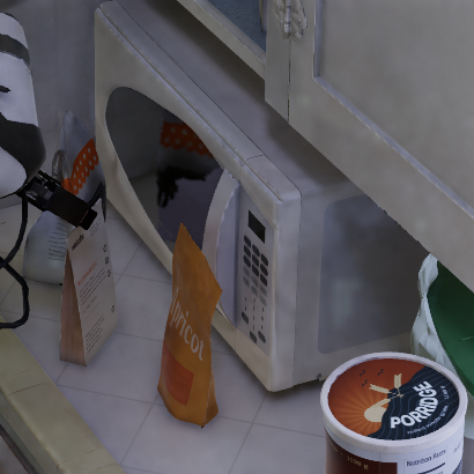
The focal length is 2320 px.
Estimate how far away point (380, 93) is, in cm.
209.5
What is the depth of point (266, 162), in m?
2.341
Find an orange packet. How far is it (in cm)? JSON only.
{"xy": [190, 301], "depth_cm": 235.2}
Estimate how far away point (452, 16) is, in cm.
195.4
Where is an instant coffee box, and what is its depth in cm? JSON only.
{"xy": [96, 295], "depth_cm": 246.8}
